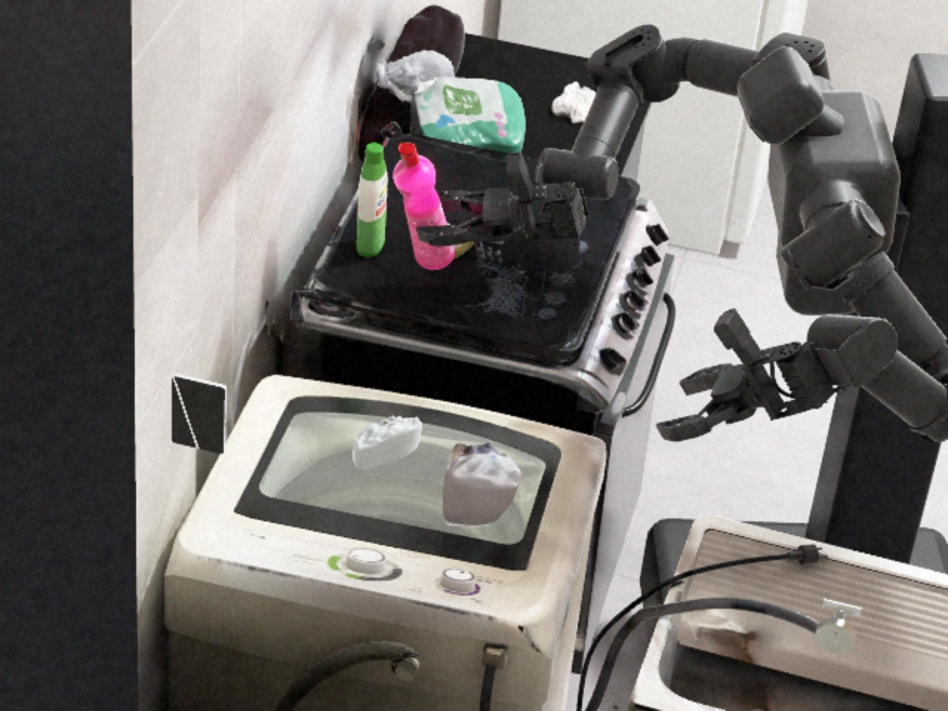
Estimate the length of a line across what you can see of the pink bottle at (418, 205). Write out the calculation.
Real size ≈ 6.1 cm
Opposite edges: (404, 209), (439, 201)
Size in pixels = sqrt((439 - 404)^2 + (209 - 201)^2) = 36 px
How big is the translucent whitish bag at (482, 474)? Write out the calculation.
Real size ≈ 12.9 cm
Opposite edges: (482, 444), (482, 525)
Size in pixels = 525 - 444 = 81 px
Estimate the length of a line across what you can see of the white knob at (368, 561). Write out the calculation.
Real size ≈ 5.7 cm
Opposite edges: (346, 558), (385, 564)
Size in pixels = sqrt((385 - 346)^2 + (564 - 558)^2) = 39 px
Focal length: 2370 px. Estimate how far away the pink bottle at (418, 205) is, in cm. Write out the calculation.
Depth = focal length * real size / size in pixels = 2370 * 6.1 / 36 = 401.6 cm
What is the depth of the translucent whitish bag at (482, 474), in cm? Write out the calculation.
Depth = focal length * real size / size in pixels = 2370 * 12.9 / 81 = 377.4 cm
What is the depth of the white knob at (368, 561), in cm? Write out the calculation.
Depth = focal length * real size / size in pixels = 2370 * 5.7 / 39 = 346.4 cm
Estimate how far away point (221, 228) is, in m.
3.783
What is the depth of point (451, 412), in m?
3.935
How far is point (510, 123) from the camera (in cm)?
458.8
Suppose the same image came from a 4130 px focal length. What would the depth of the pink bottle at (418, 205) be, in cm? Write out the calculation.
Depth = focal length * real size / size in pixels = 4130 * 6.1 / 36 = 699.8 cm
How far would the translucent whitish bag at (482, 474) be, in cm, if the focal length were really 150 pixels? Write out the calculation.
Depth = focal length * real size / size in pixels = 150 * 12.9 / 81 = 23.9 cm
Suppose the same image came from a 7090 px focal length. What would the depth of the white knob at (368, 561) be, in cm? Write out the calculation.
Depth = focal length * real size / size in pixels = 7090 * 5.7 / 39 = 1036.2 cm
